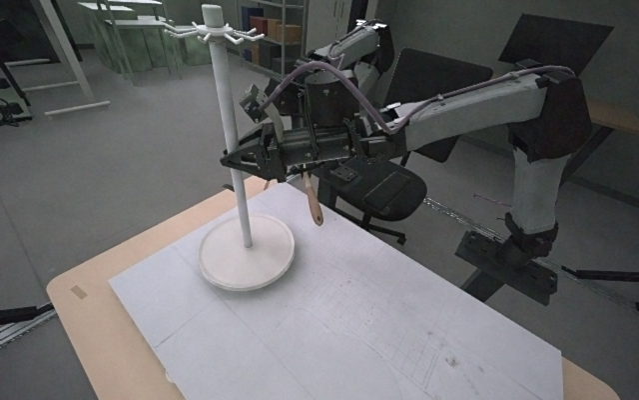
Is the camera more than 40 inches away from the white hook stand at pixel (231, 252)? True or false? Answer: False.
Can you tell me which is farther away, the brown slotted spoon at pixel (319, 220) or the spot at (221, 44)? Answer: The farther one is the brown slotted spoon at pixel (319, 220).
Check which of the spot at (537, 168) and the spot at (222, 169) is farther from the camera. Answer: The more distant is the spot at (222, 169).
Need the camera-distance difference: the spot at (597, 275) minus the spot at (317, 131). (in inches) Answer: 42.0 inches behind.
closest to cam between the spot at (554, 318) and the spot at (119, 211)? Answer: The spot at (554, 318) is closer to the camera.
